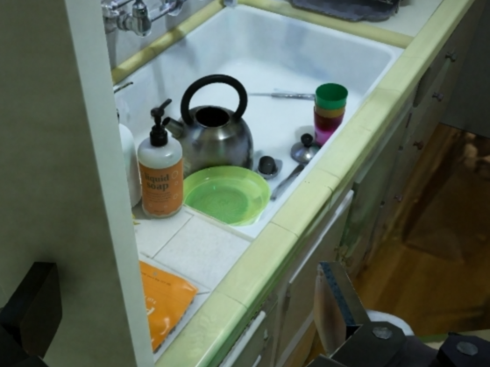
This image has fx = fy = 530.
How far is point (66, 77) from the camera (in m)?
0.123
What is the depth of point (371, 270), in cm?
192.9
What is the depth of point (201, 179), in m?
1.095
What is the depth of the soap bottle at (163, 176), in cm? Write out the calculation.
Physical size ≈ 6.4 cm
Endpoints: (141, 178), (183, 176)
Apparent size = sqrt((183 - 141)^2 + (178 - 176)^2) = 42 px
Distance from the camera = focal length * physical size / apparent size = 530 * 6.4 / 42 = 80.8 cm
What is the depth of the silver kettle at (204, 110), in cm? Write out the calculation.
Physical size ≈ 18.1 cm
Endpoints: (200, 78), (213, 167)
Apparent size = sqrt((213 - 200)^2 + (167 - 78)^2) = 90 px
Distance from the camera = focal length * physical size / apparent size = 530 * 18.1 / 90 = 106.6 cm
